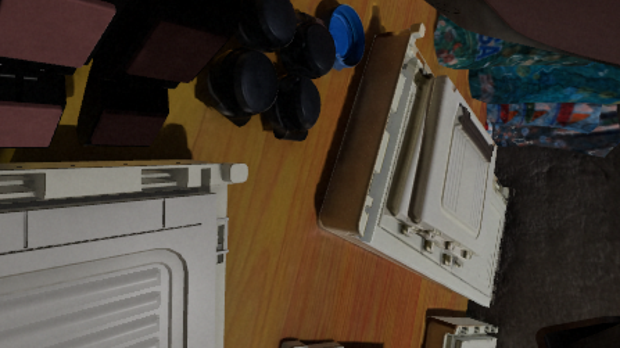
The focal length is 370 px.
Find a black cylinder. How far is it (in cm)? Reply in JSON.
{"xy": [296, 103], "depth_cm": 27.8}
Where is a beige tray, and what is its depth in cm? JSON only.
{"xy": [368, 117], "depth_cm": 36.9}
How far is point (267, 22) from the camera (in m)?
0.253
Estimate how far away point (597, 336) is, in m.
0.097
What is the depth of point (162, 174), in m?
0.202
